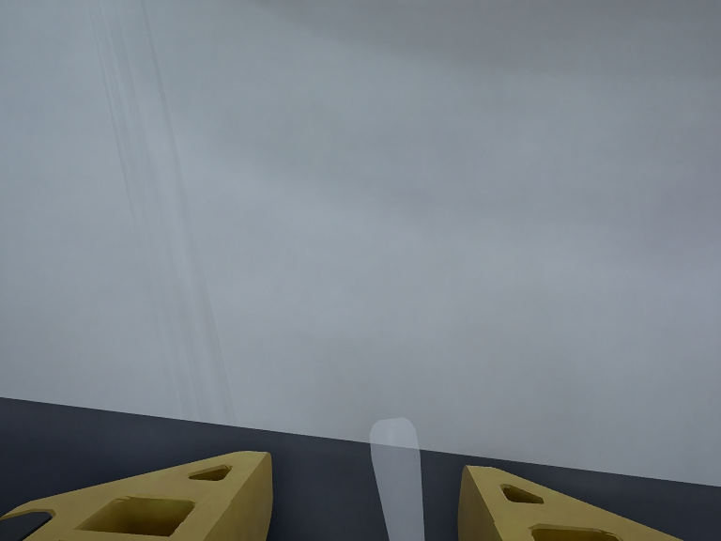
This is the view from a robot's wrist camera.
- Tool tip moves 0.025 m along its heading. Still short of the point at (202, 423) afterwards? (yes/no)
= no
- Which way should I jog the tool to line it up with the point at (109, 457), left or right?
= left
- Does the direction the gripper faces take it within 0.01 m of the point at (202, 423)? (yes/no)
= no
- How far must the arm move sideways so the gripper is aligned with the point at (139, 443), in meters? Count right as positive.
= -0.044
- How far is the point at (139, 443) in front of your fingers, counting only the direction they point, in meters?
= 0.010
